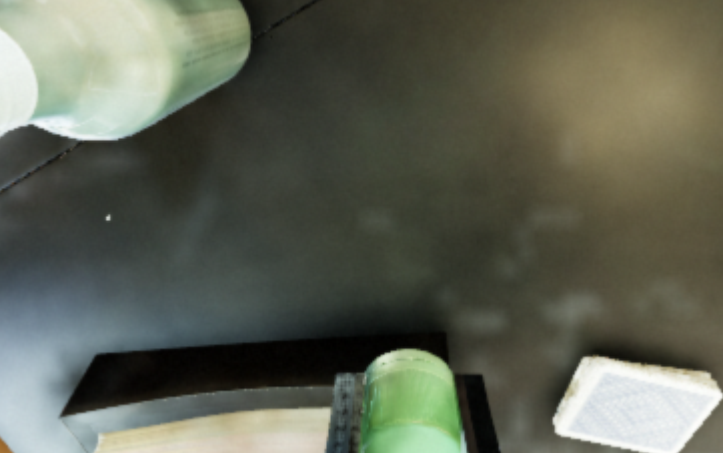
<question>Report the depth value at the black slab at (307, 367). Report lengths in cm. Round it.</question>
<answer>27 cm.</answer>
<question>Report the depth value at the translucent bottle at (85, 63). Report lengths in cm. Round it.</question>
<answer>11 cm.</answer>
<question>Report the depth value at the playing card at (631, 401). Report lengths in cm. Round it.</question>
<answer>29 cm.</answer>
<question>Report the depth value at the surface at (461, 385). Report lengths in cm. Round it.</question>
<answer>11 cm.</answer>
<question>Report the depth value at the surface at (641, 43). Report lengths in cm. Round it.</question>
<answer>21 cm.</answer>
<question>Report the depth value at the surface at (515, 129). Report lengths in cm. Round it.</question>
<answer>23 cm.</answer>
